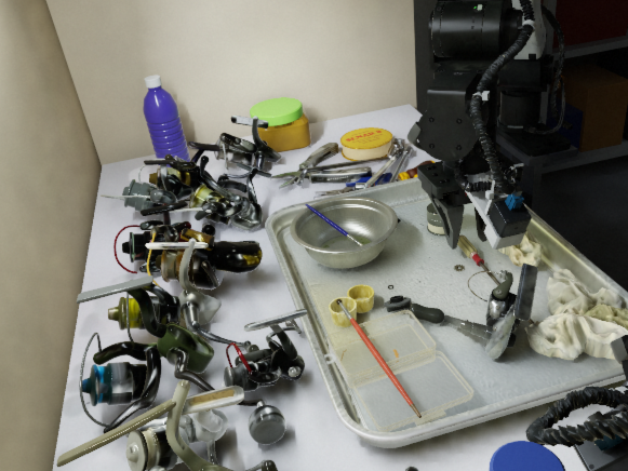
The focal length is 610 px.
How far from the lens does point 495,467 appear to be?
0.807 ft

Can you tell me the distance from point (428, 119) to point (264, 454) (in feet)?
1.118

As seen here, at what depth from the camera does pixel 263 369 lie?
58.2 cm

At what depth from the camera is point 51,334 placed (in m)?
0.642

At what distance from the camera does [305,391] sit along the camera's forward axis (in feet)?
1.953

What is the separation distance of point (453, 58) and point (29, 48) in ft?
1.835

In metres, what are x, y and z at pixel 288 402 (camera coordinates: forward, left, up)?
(0.586, 0.025, -0.160)

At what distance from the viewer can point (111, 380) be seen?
1.852 ft

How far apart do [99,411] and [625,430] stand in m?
0.506

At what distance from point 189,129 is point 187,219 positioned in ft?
0.950

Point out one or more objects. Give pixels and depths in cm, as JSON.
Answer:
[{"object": "yellow handled screwdriver", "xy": [469, 247], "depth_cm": 74.2}]

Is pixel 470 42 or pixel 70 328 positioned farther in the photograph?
pixel 70 328

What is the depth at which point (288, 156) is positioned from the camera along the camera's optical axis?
3.538 feet

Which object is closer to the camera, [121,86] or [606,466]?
[606,466]

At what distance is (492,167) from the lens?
0.512m

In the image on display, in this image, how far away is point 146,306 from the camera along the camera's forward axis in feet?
1.908

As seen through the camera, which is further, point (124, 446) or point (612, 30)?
point (612, 30)

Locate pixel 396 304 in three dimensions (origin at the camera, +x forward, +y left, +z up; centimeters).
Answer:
(66.5, -8.9, -7.5)
